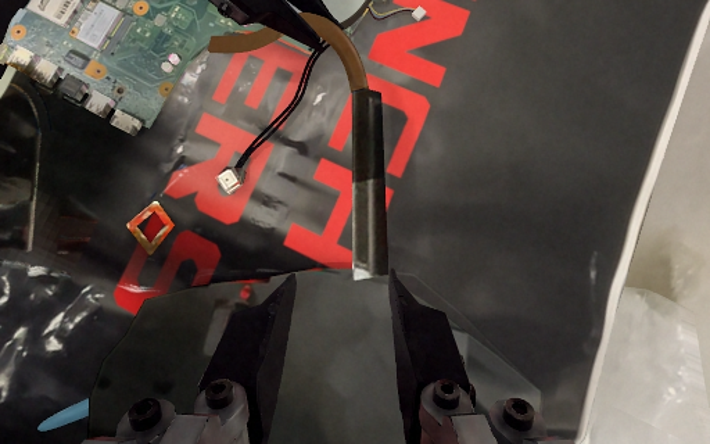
[request] Measure how much further back the surface at 113,86 is relative to the heat pipe at pixel 365,211. Give it in centimeters.
[reply] 8.1cm
[request] Measure how much further back the light blue handle at pixel 72,412 is relative to the surface at 534,419. Give it in centimeters.
[reply] 13.7cm
[request] Measure how much further back the black cable at pixel 225,176 is relative to the surface at 253,346. Give it in centimeters.
[reply] 14.0cm
[request] Measure how much further back the surface at 305,441 is relative to the surface at 444,346. Give it in centimeters.
[reply] 11.2cm
[request] Let me check the distance from the light blue handle at pixel 72,412 to the surface at 534,419. Give it in centimeters.
[reply] 24.1cm
[request] Looking at this photo, what's the depth of the surface at 694,398, in centimeters?
[reply] 20.4cm
[request] Need depth of the surface at 304,426 from the camera. Give it in centimeters.
[reply] 20.6cm
[request] I'd like to know the distance between the black cable at pixel 225,176 and the surface at 694,398. Give it in centimeters.
[reply] 28.4cm
